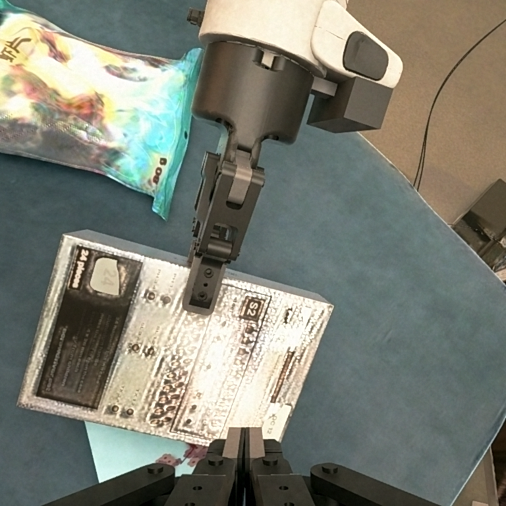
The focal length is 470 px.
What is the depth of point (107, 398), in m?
0.323
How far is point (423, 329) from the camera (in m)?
0.470
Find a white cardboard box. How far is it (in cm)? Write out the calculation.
Position in the image: (113, 322)
Endpoints: (40, 315), (302, 385)
Size in the image = sqrt((302 - 40)**2 + (385 - 315)**2) = 271 px
Actual size ~ 18.7 cm
Depth = focal length * actual size / size in the image = 470 * 18.7 / 271 = 32.4 cm
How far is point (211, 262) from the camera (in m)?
0.305
